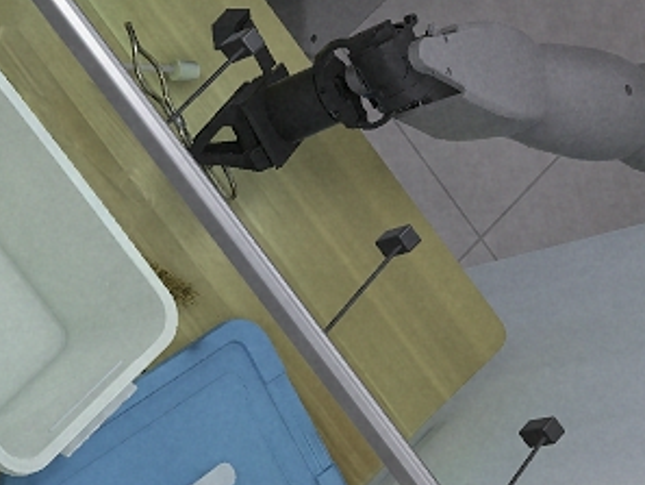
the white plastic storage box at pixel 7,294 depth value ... 2.80 m
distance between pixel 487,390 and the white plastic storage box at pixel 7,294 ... 0.54 m
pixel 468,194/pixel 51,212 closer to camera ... pixel 51,212
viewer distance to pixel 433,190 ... 4.00 m
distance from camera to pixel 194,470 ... 2.87 m
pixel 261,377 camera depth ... 2.92 m
